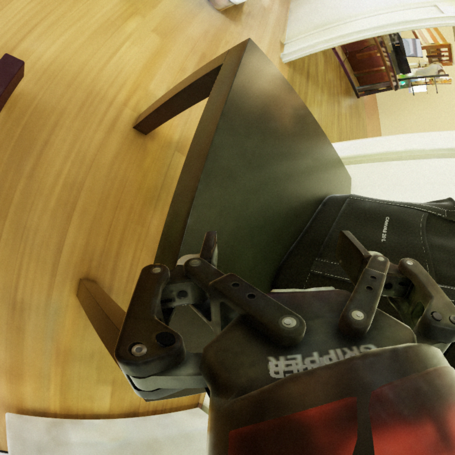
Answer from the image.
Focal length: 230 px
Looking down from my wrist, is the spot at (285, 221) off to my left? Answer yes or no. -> no
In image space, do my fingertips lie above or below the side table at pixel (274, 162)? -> The fingertips appear below the side table at pixel (274, 162) in the photo.
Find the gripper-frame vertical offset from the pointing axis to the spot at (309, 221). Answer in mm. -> It's 95 mm down in the gripper's frame.
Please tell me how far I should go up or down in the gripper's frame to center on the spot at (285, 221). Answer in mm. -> The gripper should go 71 mm down.
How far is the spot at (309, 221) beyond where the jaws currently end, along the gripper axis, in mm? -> Roughly 260 mm ahead of the tips.
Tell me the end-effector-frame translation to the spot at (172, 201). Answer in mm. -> It's 107 mm to the left, 10 mm down and 115 mm forward in the gripper's frame.
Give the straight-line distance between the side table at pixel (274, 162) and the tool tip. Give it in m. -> Approximately 0.218 m.
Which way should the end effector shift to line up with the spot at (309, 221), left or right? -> Confirmed: right.
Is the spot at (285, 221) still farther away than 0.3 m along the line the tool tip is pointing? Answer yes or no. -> no
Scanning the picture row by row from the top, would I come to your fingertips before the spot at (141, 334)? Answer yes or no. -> Yes.
